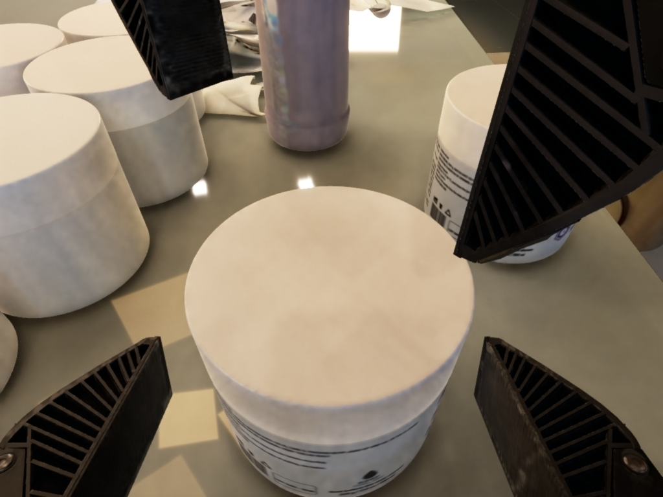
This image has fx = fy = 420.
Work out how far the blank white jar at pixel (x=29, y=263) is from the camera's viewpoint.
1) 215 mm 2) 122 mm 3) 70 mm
1
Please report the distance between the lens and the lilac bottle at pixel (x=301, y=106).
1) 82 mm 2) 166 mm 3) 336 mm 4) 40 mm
3
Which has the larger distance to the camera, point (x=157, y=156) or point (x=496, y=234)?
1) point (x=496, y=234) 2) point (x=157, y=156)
2
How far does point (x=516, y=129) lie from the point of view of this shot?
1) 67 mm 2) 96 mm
1
